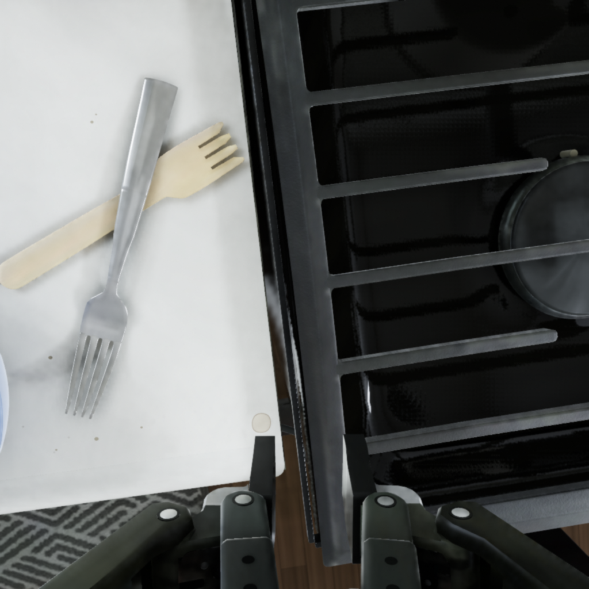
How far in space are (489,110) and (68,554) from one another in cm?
129.7

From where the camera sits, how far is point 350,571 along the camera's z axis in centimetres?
142.5

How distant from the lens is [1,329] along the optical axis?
0.385 metres

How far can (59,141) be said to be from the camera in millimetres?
372

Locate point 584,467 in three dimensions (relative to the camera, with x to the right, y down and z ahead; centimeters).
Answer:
(19.9, 11.9, 44.1)

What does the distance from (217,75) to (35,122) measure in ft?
0.355

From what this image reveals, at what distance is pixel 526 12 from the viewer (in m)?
0.416

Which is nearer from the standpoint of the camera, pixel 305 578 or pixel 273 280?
pixel 273 280

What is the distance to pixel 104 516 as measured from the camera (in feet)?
4.422

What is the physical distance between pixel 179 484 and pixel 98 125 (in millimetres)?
226

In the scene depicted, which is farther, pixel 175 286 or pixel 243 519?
pixel 175 286

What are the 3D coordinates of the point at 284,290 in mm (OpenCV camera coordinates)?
(-6, -3, 392)

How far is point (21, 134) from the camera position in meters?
0.369

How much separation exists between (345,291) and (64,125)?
0.199 meters

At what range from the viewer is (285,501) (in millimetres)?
1386

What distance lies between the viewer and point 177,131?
377 mm

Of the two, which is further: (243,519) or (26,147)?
(26,147)
